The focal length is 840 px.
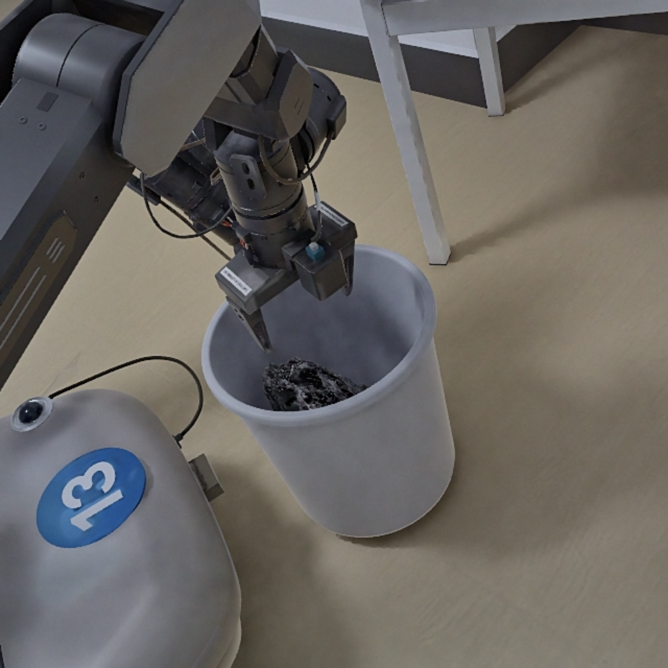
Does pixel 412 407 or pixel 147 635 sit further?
pixel 412 407

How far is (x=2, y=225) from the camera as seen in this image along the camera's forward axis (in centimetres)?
35.6

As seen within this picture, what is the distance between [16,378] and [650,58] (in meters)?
1.136

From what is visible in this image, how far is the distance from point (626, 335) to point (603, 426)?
5.41 inches

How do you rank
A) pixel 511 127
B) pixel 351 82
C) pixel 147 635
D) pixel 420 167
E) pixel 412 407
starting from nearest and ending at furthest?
pixel 147 635 → pixel 412 407 → pixel 420 167 → pixel 511 127 → pixel 351 82

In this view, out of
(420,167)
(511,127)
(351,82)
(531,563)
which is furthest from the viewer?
(351,82)

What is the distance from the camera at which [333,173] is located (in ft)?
4.658

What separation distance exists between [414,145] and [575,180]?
0.311m

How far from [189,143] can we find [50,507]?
0.362 m

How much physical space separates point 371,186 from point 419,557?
678 millimetres

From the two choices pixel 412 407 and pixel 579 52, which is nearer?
pixel 412 407

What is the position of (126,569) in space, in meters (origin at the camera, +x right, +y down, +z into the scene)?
(-0.176, 0.200, 0.719)

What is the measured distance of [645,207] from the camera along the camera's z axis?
115.0cm

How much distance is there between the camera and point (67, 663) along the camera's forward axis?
672 mm

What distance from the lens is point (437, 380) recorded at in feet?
2.692

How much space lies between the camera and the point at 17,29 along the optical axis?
15.56 inches

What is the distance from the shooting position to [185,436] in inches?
42.98

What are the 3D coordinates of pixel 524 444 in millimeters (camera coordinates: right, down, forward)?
(212, 122, 938)

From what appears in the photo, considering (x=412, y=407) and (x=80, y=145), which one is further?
(x=412, y=407)

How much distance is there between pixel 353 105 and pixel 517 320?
663 millimetres

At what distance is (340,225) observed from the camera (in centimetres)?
71.7

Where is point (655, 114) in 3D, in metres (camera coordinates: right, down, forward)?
(0.491, -0.335, 1.286)

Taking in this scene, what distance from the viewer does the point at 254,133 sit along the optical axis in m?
0.586
